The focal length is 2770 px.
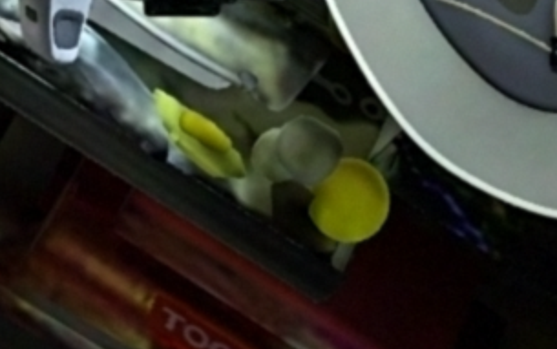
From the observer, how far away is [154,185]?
90.35 inches

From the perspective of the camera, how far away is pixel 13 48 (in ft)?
7.533

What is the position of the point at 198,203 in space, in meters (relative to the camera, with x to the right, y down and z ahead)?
(-0.066, 0.024, 2.293)

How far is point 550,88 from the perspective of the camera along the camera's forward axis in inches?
85.73

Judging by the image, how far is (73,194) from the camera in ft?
8.915

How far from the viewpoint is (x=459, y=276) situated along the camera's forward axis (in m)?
2.796

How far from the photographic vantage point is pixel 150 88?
2.346 m

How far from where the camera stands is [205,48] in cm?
228.7

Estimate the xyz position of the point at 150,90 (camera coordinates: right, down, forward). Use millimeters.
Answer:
(-108, -71, 2345)

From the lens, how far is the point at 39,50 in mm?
2033

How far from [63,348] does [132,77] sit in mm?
632

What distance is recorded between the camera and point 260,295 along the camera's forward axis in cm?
270.8

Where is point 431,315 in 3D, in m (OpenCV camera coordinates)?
(0.153, 0.140, 2.759)
